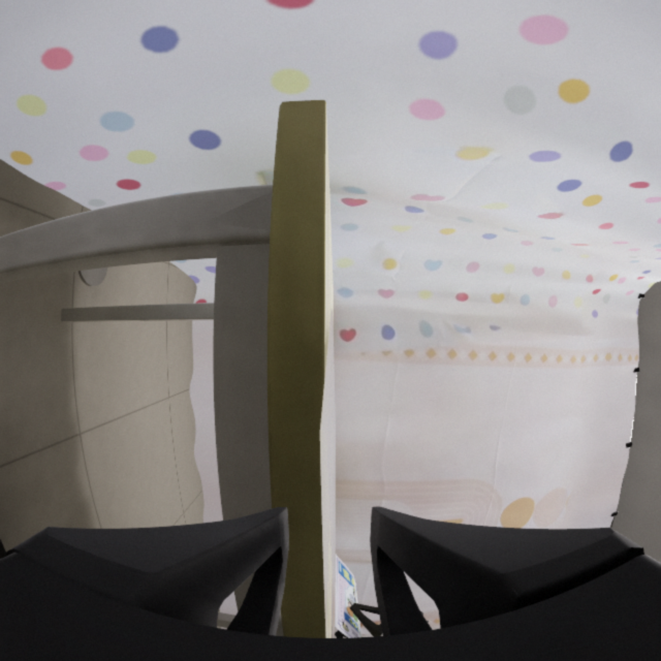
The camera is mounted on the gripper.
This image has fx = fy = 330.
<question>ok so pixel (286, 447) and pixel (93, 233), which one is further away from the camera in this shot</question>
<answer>pixel (93, 233)</answer>
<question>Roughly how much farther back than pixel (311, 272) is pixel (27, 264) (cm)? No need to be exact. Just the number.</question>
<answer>4</answer>
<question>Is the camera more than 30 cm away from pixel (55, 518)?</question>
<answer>yes</answer>
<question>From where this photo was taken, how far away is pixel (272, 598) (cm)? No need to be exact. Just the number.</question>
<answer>6</answer>
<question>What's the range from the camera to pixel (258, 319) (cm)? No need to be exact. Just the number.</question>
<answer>18</answer>
